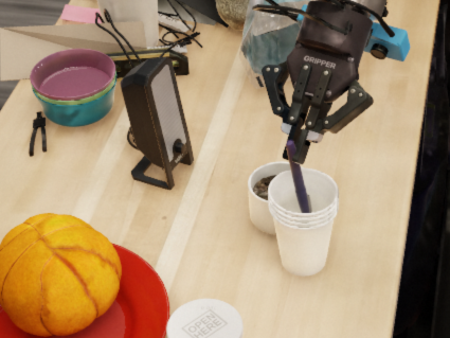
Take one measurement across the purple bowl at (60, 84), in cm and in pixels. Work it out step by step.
Actual size ≈ 11.5 cm
Edges: (30, 74), (114, 74)
Apparent size = 114 - 30 = 84 px
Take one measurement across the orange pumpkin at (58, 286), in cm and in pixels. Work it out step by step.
Actual size ≈ 13.4 cm
Edges: (58, 214), (58, 335)
Apparent size = 335 - 214 = 121 px
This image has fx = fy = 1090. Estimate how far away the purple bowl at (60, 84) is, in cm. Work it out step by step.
Depth = focal length × actual size / apparent size = 1090 × 11.5 / 84 = 149.2 cm
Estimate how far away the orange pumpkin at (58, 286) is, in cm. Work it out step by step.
Depth = focal length × actual size / apparent size = 1090 × 13.4 / 121 = 120.7 cm
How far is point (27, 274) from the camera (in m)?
1.17
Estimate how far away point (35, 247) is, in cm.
118.4
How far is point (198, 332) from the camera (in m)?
1.11
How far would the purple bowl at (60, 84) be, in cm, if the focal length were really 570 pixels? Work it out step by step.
Depth = focal length × actual size / apparent size = 570 × 11.5 / 84 = 78.0 cm
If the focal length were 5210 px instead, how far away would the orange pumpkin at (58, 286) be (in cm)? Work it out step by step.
Depth = focal length × actual size / apparent size = 5210 × 13.4 / 121 = 577.0 cm
